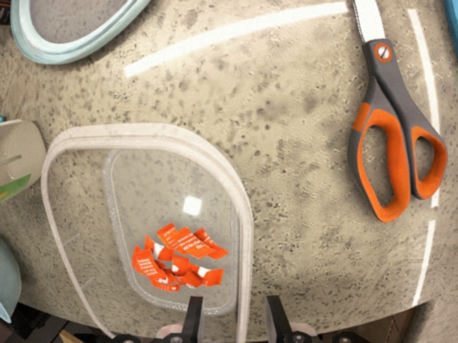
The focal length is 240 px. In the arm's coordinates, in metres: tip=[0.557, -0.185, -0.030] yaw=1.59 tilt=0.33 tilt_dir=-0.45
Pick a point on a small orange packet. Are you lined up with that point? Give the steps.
Small orange packet: at (217, 255)
Going straight down, the gripper lands at: (238, 294)
Gap right in the picture ≈ -0.020 m
Gap up in the picture ≈ 0.002 m
Picture right, in the arm's axes = (cos(yaw), sin(yaw)) = (cos(1.59), sin(1.59)) = (-0.019, 1.000)
Picture up, in the arm's axes = (-sin(yaw), cos(yaw)) = (-1.000, -0.019)
Move = gap right * picture right + gap up * picture up = -0.020 * (-0.019, 1.000) + 0.002 * (-1.000, -0.019) = (-0.002, -0.020) m
Goal = tip + move = (0.557, -0.185) + (-0.002, -0.020) = (0.555, -0.205) m
Length of the move = sqrt((-0.002)^2 + (-0.020)^2) = 0.02010 m
Lined up (within 0.02 m)? 0.02010 >= 0.02, so no
